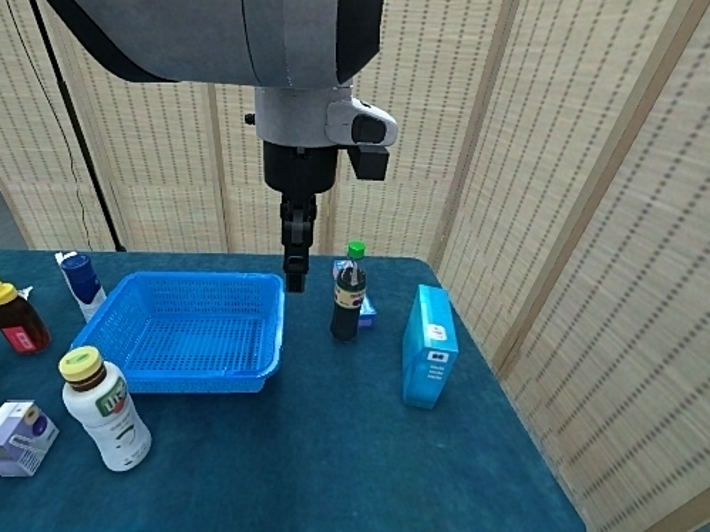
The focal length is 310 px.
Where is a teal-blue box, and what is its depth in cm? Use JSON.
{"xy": [436, 333], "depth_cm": 51.1}
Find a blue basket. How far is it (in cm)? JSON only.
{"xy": [138, 347], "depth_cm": 64.7}
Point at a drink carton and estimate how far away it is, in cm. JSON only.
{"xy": [20, 435], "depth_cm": 43.3}
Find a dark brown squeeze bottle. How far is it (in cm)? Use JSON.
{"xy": [33, 332], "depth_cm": 60.5}
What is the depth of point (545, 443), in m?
0.826
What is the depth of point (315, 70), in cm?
16.9
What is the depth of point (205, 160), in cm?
129.3
